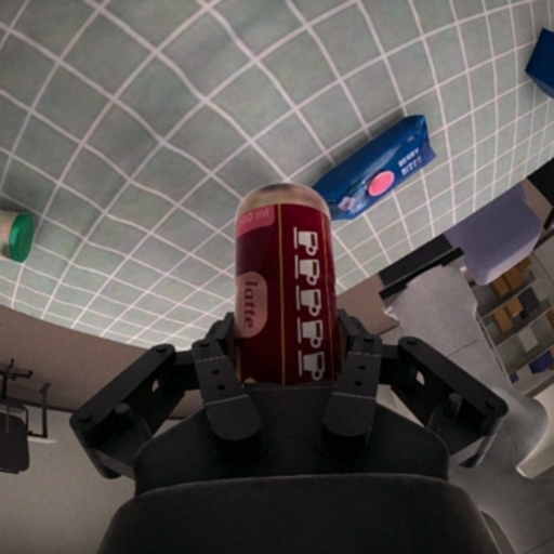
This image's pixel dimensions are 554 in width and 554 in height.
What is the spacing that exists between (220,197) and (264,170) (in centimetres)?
4.1

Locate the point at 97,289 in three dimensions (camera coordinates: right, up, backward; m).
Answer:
(-0.195, -0.014, -0.250)

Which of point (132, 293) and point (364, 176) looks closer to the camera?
point (364, 176)

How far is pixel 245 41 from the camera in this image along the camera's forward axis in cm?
11.0

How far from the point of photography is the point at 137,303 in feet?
0.95

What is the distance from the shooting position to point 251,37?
109 millimetres

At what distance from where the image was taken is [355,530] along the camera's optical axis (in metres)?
0.02

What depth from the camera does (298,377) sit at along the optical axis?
10.6 cm

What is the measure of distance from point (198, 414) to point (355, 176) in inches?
7.09

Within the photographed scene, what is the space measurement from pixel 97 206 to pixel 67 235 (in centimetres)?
4.8

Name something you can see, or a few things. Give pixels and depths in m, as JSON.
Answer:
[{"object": "blue pouch", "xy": [385, 150], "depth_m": 0.172}]

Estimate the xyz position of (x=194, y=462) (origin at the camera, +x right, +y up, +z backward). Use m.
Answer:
(-0.020, -0.044, -0.052)

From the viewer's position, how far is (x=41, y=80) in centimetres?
8.5

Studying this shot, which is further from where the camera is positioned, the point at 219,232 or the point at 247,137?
the point at 219,232

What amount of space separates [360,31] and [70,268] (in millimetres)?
311

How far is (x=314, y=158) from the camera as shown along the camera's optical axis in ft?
0.65

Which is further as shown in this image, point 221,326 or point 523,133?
point 523,133

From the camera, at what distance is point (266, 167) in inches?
7.61
